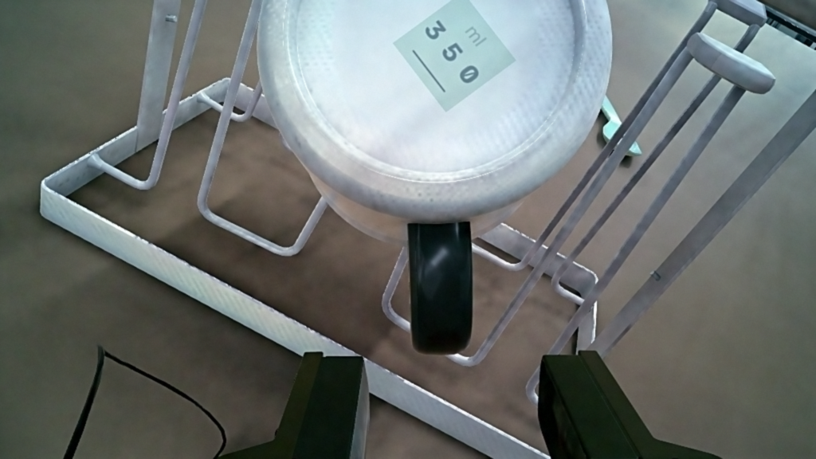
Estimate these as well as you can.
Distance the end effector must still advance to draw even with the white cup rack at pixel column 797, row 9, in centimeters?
About 3.6 cm.

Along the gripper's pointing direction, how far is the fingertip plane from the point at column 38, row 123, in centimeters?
11.9 cm along the approach axis.

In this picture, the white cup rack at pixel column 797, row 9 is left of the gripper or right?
Right, as far as I can tell.

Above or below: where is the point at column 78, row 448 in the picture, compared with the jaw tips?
The point at column 78, row 448 appears below the jaw tips in the picture.

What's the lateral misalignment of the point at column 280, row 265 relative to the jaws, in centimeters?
Around 6.7 cm to the left.

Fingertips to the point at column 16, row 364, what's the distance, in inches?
The fingertips are 5.3 in from the point at column 16, row 364.

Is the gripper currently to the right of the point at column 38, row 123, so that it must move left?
Yes.

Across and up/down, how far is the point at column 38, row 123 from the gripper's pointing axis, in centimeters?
The sideways and vertical offset from the gripper's axis to the point at column 38, row 123 is 17.5 cm to the left and 6.0 cm up.

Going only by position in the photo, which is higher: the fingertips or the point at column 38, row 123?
The point at column 38, row 123 is higher in the photo.

